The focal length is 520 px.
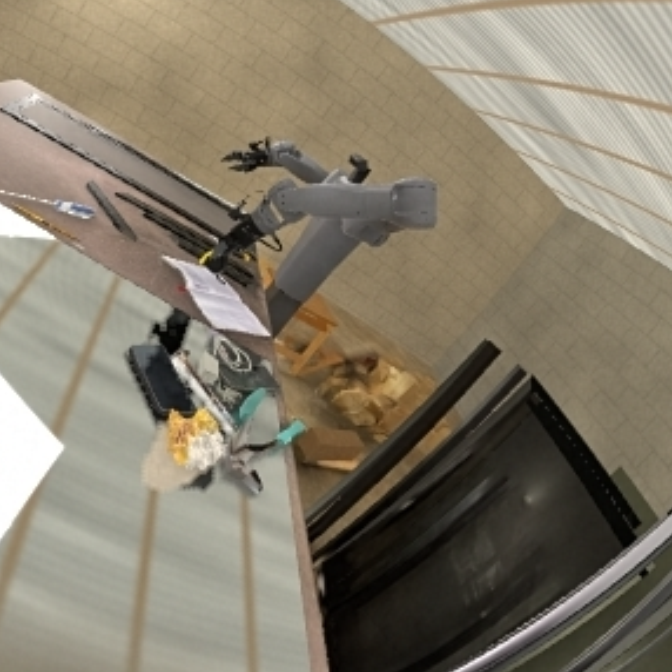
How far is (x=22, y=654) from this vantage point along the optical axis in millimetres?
366

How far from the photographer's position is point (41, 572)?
1.482 ft

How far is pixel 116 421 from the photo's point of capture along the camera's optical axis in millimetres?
721

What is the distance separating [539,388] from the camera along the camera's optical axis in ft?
5.70

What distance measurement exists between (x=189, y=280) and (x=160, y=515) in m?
0.71

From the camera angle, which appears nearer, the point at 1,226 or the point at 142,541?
the point at 142,541

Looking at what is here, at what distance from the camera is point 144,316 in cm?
100.8

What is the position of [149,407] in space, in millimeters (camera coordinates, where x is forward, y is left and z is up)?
(802, 300, -120)

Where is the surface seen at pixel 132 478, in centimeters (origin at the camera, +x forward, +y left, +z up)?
(66.0, 27.3, -20.0)

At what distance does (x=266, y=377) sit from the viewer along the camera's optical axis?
115.0 cm

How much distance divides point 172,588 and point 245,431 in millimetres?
378

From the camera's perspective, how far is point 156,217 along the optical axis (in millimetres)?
1466

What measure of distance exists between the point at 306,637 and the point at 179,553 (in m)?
0.22

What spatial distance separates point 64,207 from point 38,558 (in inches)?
35.88

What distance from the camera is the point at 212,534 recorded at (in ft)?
2.25

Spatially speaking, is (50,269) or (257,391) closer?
(50,269)

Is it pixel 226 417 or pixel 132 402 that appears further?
pixel 226 417
